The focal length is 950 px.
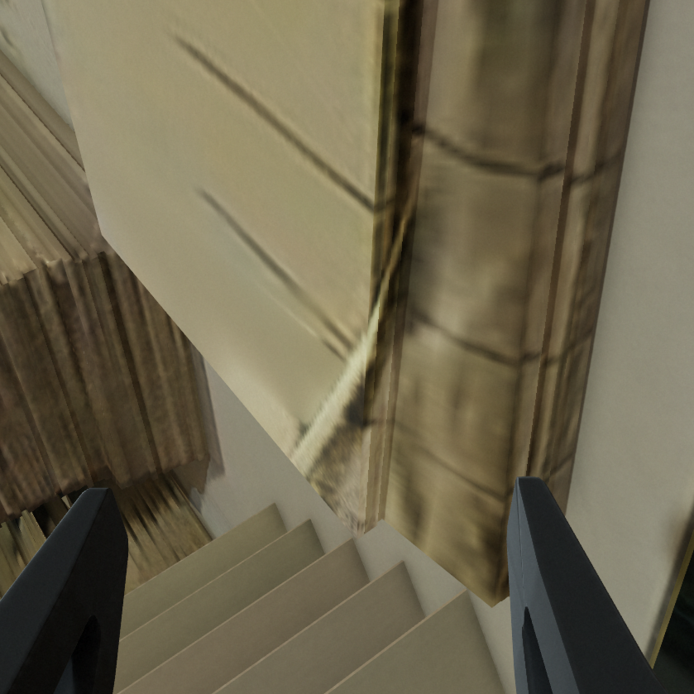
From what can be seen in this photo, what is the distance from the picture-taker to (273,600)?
0.469 metres

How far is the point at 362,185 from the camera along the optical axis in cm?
21.3

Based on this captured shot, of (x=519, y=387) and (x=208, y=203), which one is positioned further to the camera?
(x=208, y=203)

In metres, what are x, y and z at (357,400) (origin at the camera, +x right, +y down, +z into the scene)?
(0.003, 0.015, 0.275)

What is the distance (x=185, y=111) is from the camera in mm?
279

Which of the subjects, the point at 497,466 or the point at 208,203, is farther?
the point at 208,203

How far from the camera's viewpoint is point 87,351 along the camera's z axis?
55.4cm

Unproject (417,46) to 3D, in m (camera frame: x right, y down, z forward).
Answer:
(0.014, -0.061, 0.189)

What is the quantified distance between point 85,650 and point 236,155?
0.171m

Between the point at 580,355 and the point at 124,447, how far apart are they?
0.435m

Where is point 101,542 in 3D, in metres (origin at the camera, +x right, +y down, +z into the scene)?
(-0.030, 0.024, 0.119)

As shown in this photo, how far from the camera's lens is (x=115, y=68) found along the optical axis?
312 mm

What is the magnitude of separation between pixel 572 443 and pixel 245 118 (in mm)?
129

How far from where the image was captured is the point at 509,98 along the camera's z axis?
0.180 m

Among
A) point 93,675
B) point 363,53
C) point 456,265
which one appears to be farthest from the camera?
point 456,265

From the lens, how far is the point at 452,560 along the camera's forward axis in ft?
1.009

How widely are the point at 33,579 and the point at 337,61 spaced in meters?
0.128

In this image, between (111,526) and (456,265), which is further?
(456,265)

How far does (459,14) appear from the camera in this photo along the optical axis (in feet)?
0.591

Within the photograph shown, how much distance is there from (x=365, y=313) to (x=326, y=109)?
0.057m

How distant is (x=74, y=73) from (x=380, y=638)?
27.7 cm

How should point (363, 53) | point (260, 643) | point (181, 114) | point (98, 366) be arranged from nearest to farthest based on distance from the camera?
point (363, 53), point (181, 114), point (260, 643), point (98, 366)

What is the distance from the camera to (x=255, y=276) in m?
0.296
